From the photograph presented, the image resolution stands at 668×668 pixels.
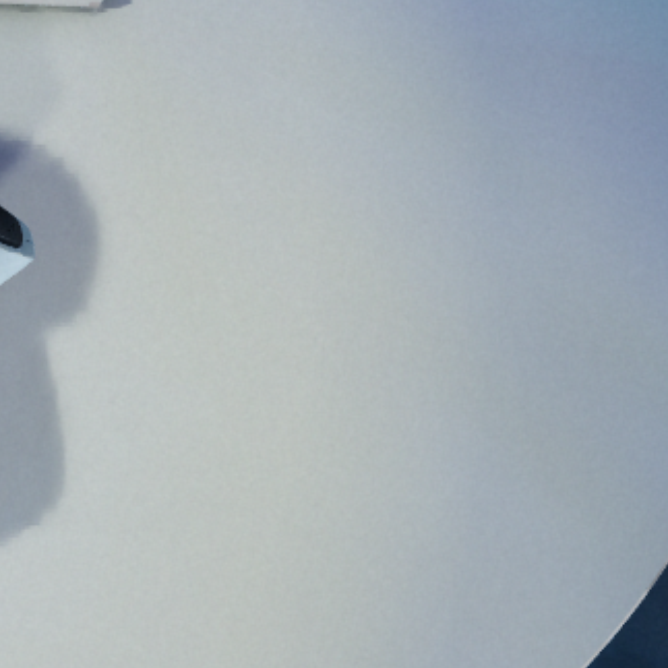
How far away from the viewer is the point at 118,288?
66.1 cm

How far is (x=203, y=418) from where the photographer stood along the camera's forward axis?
67.6 centimetres

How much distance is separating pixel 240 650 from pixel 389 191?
27.6 cm

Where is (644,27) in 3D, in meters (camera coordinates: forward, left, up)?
(0.803, -0.211, 0.209)

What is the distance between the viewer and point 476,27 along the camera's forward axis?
75.5 centimetres

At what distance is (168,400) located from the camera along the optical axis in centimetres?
66.9

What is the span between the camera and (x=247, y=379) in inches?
27.02

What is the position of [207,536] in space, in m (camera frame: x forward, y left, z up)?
(0.674, 0.070, -0.110)

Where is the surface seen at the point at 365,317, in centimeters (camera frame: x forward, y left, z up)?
(71.5, -1.8, 1.1)

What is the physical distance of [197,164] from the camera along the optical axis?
681mm

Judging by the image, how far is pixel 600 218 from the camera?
2.562ft

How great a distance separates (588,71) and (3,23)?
0.382 metres

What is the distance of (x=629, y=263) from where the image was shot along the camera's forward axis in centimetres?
78.7

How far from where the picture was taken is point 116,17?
2.186 ft

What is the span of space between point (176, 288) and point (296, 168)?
0.104 meters
